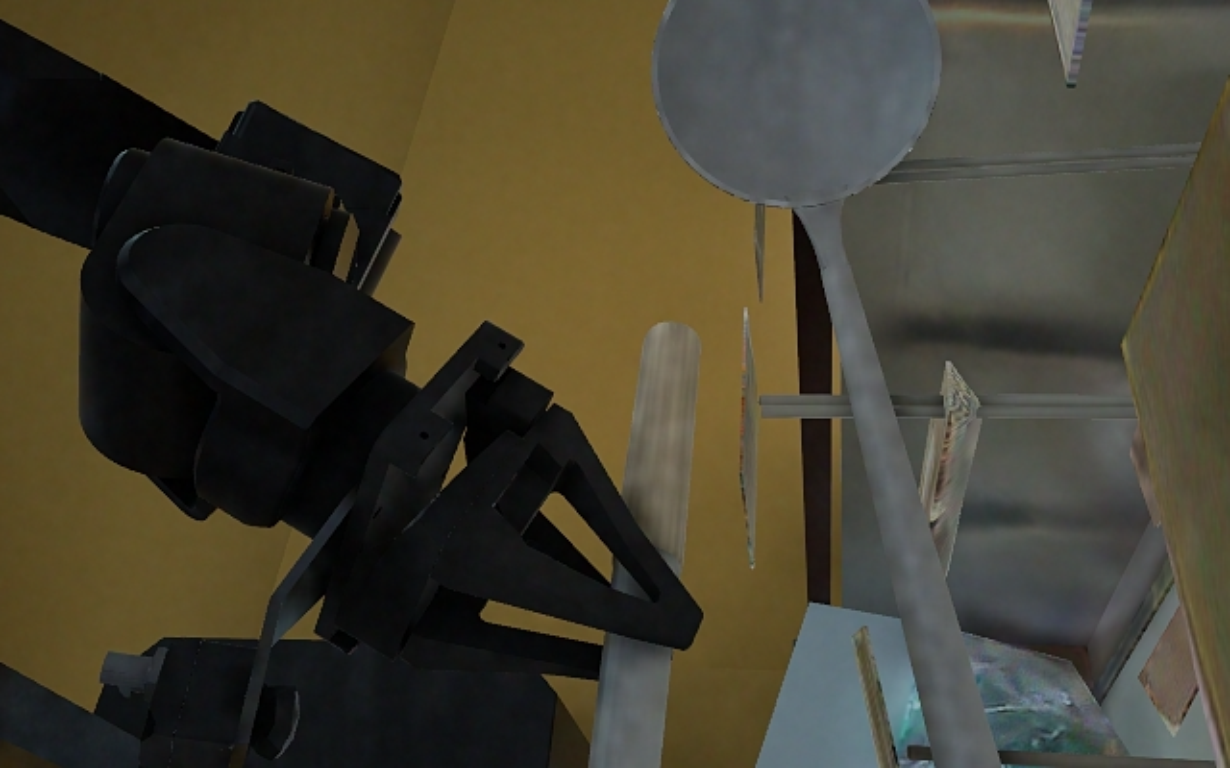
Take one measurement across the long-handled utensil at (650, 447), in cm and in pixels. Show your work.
Real size: about 2.2 cm
Endpoints: (628, 446), (691, 451)
Size in the image = sqrt((691 - 628)^2 + (451 - 446)^2) = 63 px
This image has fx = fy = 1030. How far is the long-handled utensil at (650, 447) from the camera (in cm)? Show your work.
Distance = focal length * real size / size in the image = 1030 * 2.2 / 63 = 36.0 cm
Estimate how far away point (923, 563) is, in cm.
34.8
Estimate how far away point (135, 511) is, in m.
1.801
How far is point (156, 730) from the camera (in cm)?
23.4
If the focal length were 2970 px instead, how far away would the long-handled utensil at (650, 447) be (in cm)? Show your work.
Distance = focal length * real size / size in the image = 2970 * 2.2 / 63 = 103.7 cm
